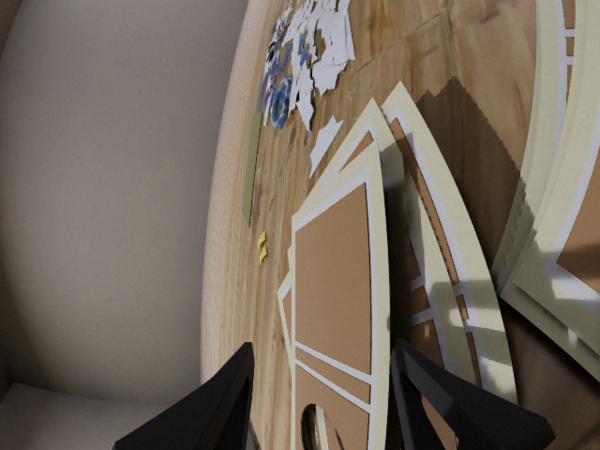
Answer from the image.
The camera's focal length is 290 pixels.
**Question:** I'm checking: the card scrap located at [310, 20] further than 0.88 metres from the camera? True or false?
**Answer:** false

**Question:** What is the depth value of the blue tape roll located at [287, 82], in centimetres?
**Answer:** ~48 centimetres

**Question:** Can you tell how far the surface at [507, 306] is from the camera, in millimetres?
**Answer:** ~117 millimetres

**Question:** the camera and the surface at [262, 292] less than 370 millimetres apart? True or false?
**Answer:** false

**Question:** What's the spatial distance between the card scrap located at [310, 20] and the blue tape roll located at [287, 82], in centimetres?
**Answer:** ~13 centimetres

